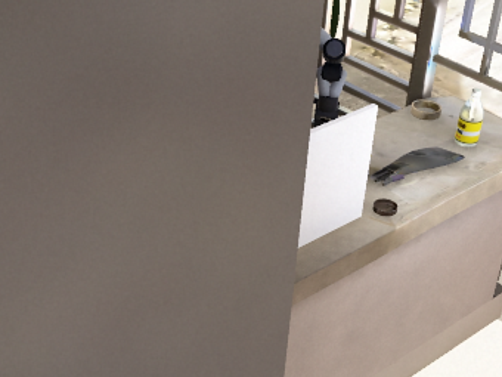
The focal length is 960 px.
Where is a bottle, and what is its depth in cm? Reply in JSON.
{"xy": [474, 105], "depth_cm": 282.3}
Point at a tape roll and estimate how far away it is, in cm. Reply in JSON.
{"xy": [437, 111], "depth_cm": 302.2}
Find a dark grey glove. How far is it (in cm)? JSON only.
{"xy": [418, 164], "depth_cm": 275.7}
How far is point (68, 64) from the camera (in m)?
1.44
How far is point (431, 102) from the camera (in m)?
3.08
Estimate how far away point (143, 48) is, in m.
1.52
